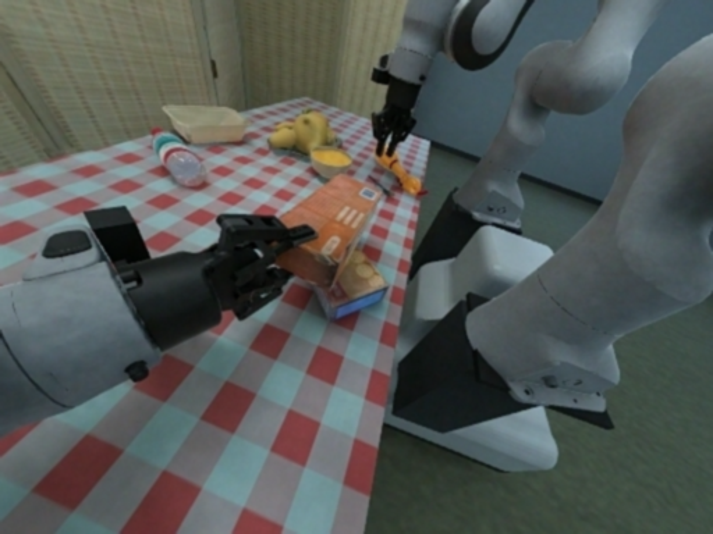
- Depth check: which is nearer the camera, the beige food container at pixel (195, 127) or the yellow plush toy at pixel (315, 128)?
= beige food container
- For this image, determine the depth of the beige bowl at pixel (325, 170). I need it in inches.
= 23
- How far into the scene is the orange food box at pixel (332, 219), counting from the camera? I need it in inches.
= 12
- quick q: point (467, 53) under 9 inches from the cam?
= Nope
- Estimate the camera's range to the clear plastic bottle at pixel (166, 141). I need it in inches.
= 18
